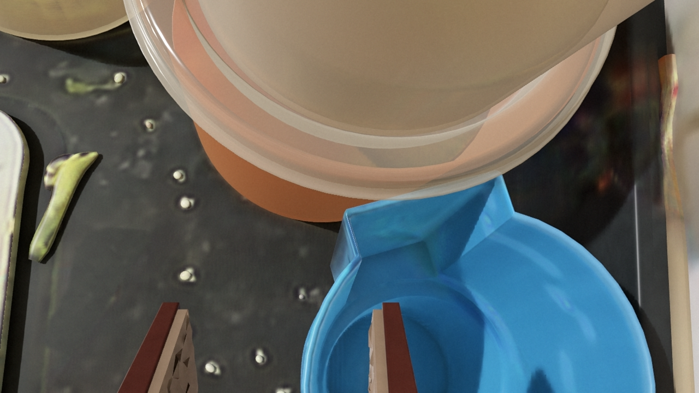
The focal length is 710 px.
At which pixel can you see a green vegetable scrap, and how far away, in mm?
(64,185), 278 mm

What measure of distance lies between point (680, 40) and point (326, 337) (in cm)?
15.3

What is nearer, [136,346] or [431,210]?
[431,210]

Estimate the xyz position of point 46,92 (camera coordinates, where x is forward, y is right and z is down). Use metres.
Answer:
(0.289, -0.124, -0.042)

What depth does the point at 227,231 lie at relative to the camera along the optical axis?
0.289 m

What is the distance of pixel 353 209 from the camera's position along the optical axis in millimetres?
180

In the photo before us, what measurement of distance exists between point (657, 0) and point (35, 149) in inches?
9.45

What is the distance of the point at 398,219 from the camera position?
0.202 m

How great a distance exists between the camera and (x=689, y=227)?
21.9 centimetres

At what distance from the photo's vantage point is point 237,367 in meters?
0.278

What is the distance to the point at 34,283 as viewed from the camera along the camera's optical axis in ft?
0.893

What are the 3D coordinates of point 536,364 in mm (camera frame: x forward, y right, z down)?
(233, 62, 55)

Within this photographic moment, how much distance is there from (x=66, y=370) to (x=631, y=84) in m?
0.228

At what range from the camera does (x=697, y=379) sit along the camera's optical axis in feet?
0.688

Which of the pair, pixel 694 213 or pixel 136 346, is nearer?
pixel 694 213

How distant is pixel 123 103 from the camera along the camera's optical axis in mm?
293

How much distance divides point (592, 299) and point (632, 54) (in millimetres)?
90

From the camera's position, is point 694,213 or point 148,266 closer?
point 694,213
